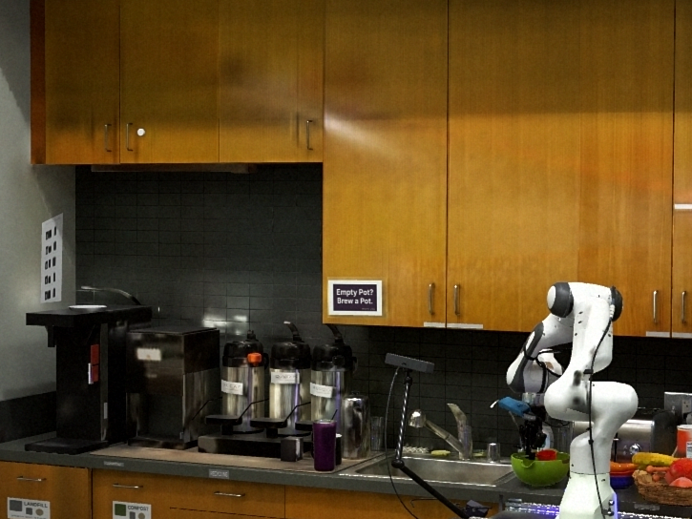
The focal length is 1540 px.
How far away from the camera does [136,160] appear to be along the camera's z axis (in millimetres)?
5615

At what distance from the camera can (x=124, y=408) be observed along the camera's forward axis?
18.754ft

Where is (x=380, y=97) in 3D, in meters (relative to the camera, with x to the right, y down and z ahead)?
(0.116, -0.544, 5.192)

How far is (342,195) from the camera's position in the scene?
17.274ft

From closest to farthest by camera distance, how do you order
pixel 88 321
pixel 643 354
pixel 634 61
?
pixel 634 61 < pixel 643 354 < pixel 88 321

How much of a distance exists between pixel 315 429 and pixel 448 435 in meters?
0.485

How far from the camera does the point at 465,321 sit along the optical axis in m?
5.087

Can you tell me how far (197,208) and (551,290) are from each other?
1.881 metres

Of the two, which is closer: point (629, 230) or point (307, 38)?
point (629, 230)

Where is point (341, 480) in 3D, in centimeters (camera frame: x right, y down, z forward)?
(-1.5, 71.1, 496.5)

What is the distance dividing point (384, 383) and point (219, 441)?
62.8cm

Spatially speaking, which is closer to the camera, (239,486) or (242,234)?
(239,486)

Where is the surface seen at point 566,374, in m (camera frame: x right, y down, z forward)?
(0.608, 0.317, 4.233)

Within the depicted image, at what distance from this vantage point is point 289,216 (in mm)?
5688

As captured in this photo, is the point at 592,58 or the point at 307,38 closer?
the point at 592,58

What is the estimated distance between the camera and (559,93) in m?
4.920

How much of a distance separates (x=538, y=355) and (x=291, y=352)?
103.8cm

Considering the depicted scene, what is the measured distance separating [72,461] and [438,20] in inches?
77.98

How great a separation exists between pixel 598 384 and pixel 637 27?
1247 mm

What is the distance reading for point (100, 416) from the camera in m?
5.583

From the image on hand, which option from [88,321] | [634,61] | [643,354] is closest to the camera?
[634,61]

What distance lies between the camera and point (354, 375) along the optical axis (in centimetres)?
559.8

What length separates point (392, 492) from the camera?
4.888 metres
